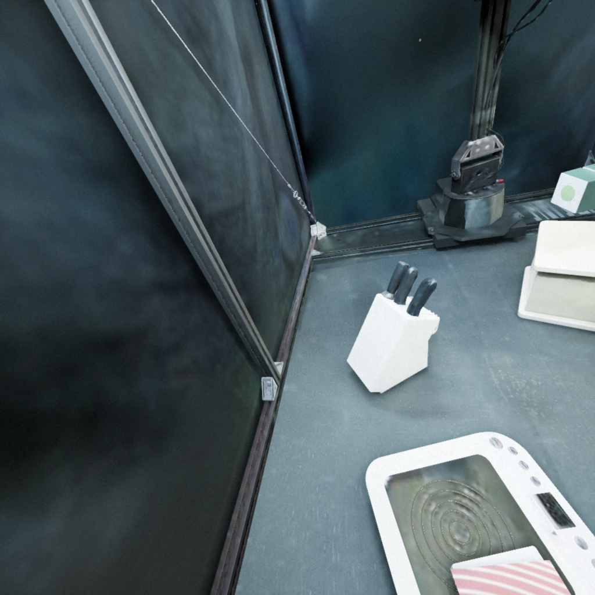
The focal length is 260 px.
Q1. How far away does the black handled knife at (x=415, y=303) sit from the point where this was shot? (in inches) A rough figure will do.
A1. About 13 inches.

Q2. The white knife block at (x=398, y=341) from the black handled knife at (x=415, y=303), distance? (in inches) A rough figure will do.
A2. About 2 inches.

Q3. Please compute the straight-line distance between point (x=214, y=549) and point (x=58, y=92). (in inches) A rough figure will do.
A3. About 18 inches.

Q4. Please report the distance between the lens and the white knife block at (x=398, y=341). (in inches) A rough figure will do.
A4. About 14 inches.

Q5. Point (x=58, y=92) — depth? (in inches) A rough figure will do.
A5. About 7 inches.

